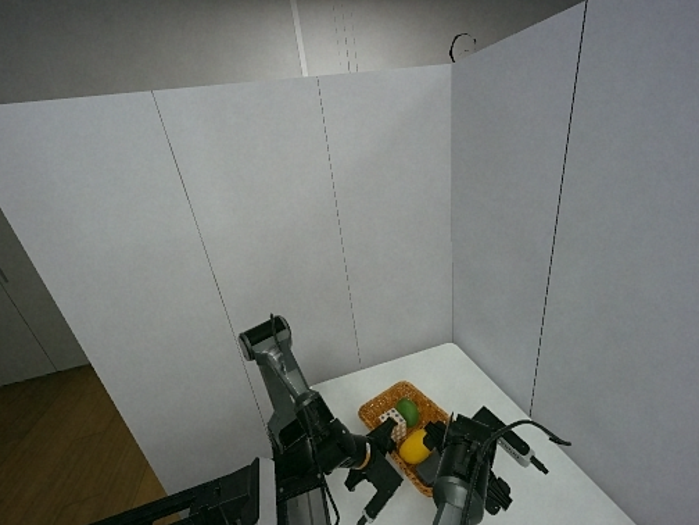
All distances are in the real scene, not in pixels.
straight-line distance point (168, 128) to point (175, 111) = 44mm
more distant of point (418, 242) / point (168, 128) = point (418, 242)
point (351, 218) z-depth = 945mm
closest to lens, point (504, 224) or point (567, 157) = point (567, 157)
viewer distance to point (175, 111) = 736mm
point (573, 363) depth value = 678mm
